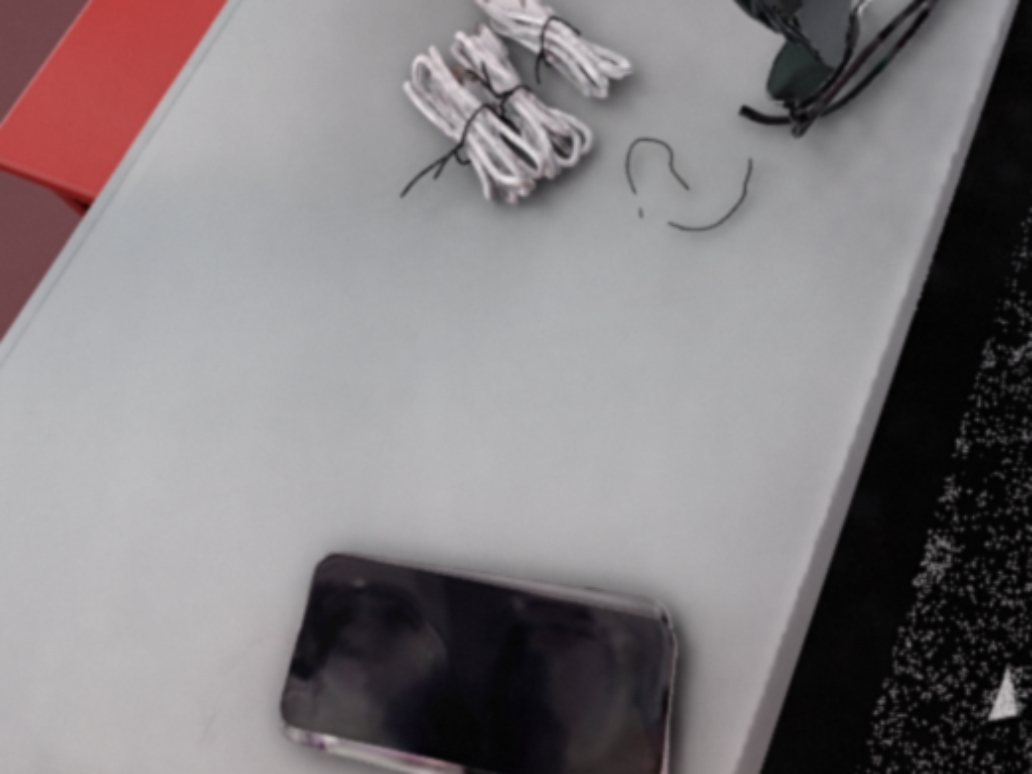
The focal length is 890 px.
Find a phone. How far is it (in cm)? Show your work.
Location: (554, 653)
Edges: (298, 628), (668, 721)
Span in the image = √((668 - 298)² + (721 - 628)²) = 382 px
Real span ≈ 14.5 cm
Depth = focal length · real span / span in the image = 890 · 14.5 / 382 = 33.8 cm
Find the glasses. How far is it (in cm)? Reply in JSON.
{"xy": [802, 86], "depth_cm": 38.7}
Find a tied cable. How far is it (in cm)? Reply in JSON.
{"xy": [487, 54], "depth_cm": 43.2}
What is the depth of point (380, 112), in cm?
45.1
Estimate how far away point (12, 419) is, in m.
0.421
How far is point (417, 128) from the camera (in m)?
0.442
